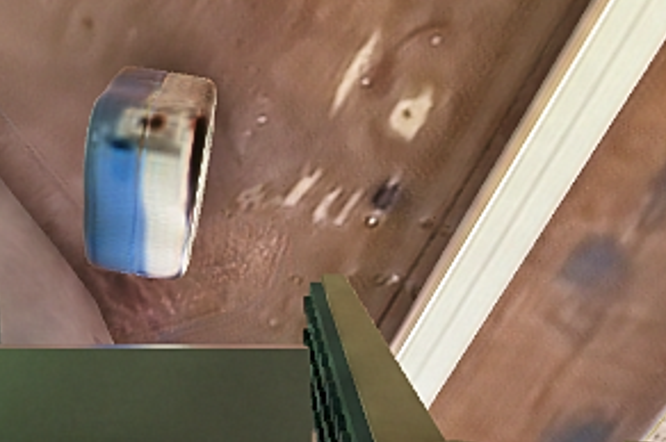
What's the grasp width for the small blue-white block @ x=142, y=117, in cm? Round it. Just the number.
3

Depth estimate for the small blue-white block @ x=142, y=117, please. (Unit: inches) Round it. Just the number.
8

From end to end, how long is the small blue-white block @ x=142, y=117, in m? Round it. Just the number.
0.06

